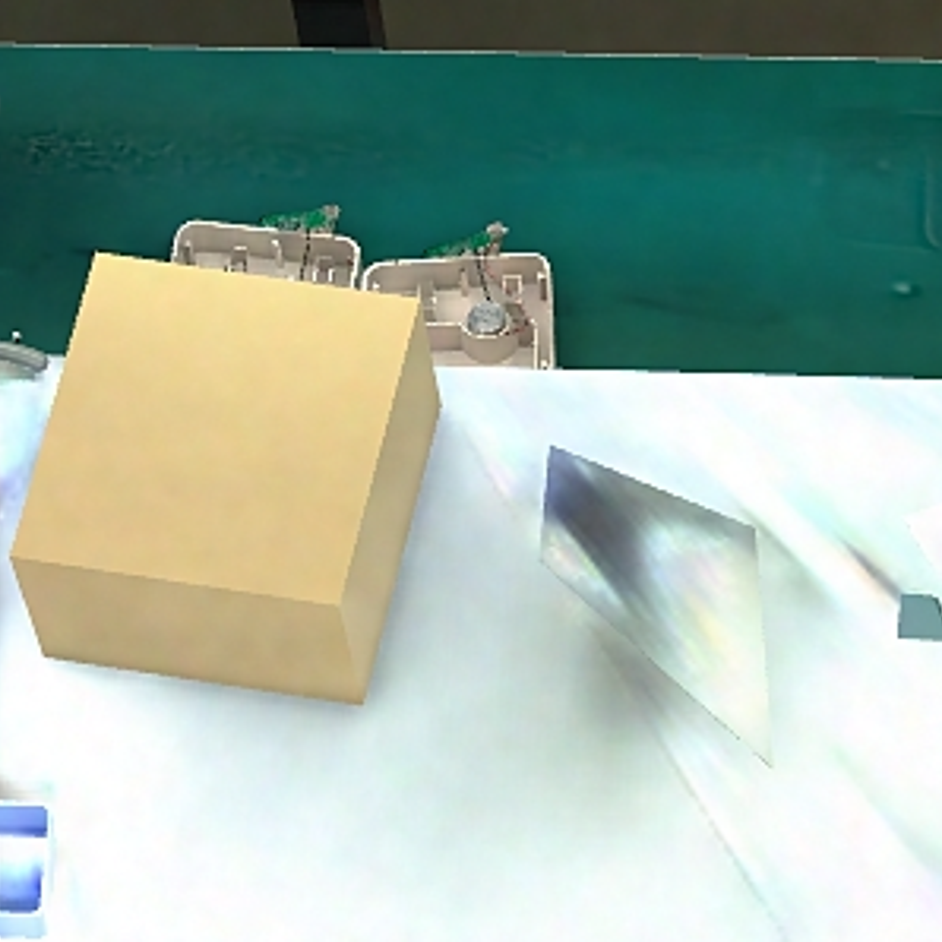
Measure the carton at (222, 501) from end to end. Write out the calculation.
True size ~ 24.2 cm
Edge pixels: (195, 678), (257, 275)
Size in pixels = sqrt((257 - 195)**2 + (678 - 275)**2) = 408 px
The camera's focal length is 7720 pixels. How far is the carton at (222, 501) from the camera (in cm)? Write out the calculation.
Depth = focal length * true size / size in pixels = 7720 * 24.2 / 408 = 457.9 cm
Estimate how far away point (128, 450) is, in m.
4.442
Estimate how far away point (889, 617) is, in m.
4.512
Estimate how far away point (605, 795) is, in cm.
448.1
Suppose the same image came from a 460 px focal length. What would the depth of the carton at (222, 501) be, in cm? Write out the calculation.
Depth = focal length * true size / size in pixels = 460 * 24.2 / 408 = 27.3 cm
